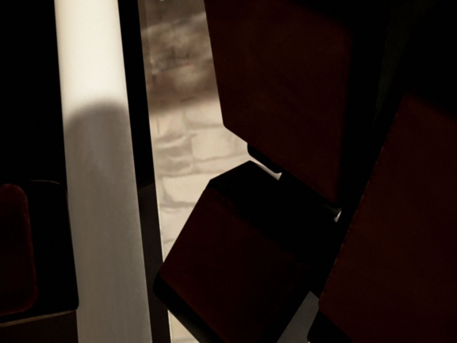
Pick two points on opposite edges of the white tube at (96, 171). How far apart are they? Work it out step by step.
True size ≈ 1.3 cm
Edge pixels: (66, 174), (134, 169)
Size in pixels = √((134 − 66)² + (174 − 169)²) = 68 px
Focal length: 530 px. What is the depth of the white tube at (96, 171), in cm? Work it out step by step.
Depth = focal length × true size ÷ size in pixels = 530 × 1.3 ÷ 68 = 10.1 cm
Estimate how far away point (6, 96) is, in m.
0.693
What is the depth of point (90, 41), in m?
0.106
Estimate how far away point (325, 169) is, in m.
0.069
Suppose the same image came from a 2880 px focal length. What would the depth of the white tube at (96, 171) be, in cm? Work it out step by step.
Depth = focal length × true size ÷ size in pixels = 2880 × 1.3 ÷ 68 = 55.1 cm
